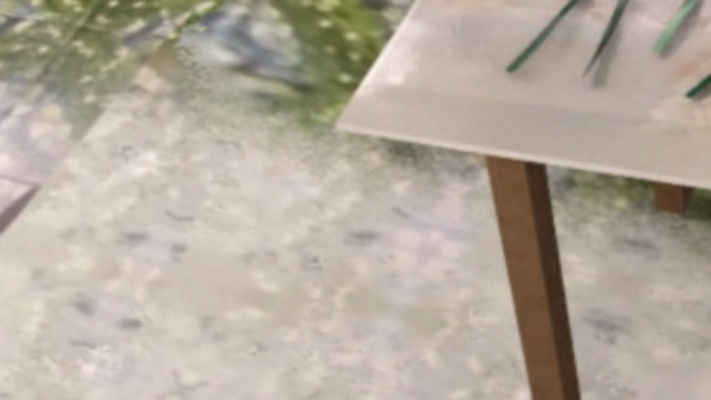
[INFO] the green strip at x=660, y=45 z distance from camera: 4.2 feet
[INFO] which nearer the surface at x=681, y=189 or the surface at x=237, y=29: the surface at x=681, y=189
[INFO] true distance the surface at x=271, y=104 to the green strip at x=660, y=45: 3.6 feet
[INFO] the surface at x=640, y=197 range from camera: 6.5 feet
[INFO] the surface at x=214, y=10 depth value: 8.2 feet
